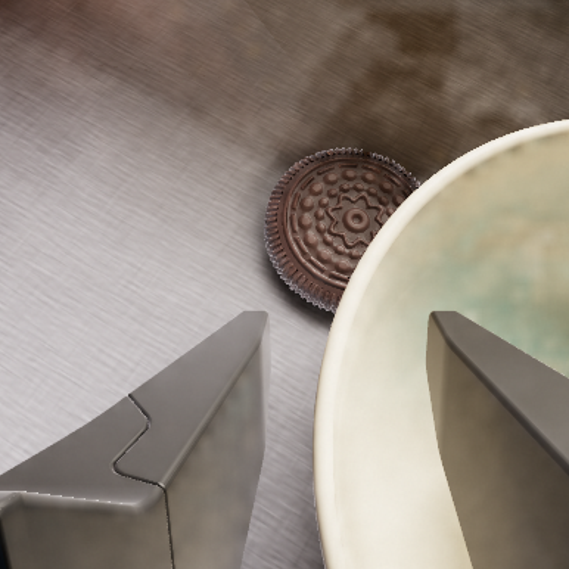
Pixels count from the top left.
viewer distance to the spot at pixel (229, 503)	7.9cm.
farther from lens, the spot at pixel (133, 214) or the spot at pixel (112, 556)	The spot at pixel (133, 214).
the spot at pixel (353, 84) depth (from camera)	18.7cm.
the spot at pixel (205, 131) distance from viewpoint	17.7cm.
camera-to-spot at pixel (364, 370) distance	12.8cm.
